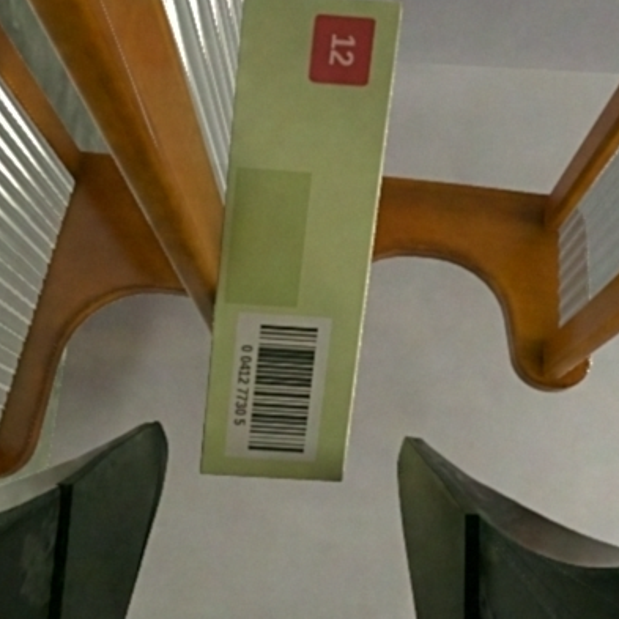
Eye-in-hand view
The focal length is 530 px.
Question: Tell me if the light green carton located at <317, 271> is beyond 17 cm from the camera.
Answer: No

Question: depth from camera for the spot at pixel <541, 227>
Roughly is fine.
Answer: Approximately 29 cm

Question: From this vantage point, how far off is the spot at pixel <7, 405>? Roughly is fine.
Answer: Approximately 26 cm

